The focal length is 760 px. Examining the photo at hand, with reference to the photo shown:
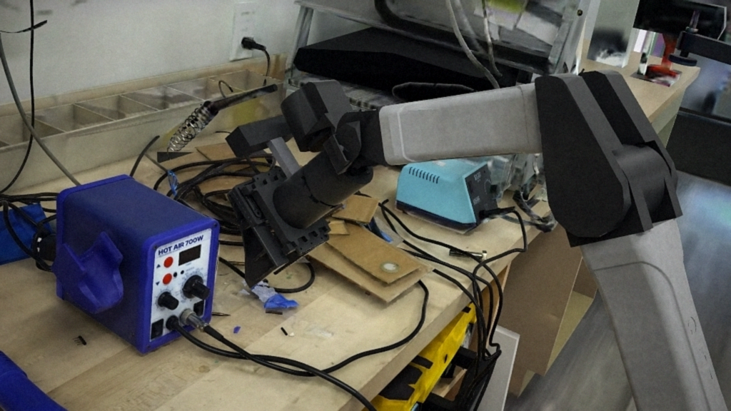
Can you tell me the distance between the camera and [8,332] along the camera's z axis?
0.807 m

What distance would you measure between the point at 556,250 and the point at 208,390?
5.276ft

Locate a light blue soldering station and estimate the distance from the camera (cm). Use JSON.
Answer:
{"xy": [462, 200], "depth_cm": 120.8}

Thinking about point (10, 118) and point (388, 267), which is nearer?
point (388, 267)

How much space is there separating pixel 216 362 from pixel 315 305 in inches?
6.99

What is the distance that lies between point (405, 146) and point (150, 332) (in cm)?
34.1

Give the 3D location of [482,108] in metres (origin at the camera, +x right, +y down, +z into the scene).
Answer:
(0.098, -0.081, 0.635)

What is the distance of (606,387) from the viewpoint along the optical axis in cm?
256.8

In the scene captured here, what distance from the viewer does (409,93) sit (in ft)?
4.648

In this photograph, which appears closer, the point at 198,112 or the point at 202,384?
the point at 202,384

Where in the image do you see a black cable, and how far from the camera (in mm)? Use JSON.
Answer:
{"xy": [426, 299], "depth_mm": 1004}

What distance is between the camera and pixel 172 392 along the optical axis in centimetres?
76.4

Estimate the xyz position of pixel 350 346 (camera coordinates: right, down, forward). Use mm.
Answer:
(-18, 165, 890)

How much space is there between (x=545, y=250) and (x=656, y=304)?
170.7 centimetres

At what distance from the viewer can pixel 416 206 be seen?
4.097ft

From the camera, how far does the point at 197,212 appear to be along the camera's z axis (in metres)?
0.830

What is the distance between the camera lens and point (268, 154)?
1.241 m

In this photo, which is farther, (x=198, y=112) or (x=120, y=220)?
(x=198, y=112)

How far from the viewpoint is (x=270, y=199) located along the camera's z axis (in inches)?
32.89

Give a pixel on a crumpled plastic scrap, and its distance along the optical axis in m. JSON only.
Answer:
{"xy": [260, 291], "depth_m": 0.949}

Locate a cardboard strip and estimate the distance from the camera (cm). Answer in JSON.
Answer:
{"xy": [377, 252], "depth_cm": 103.3}
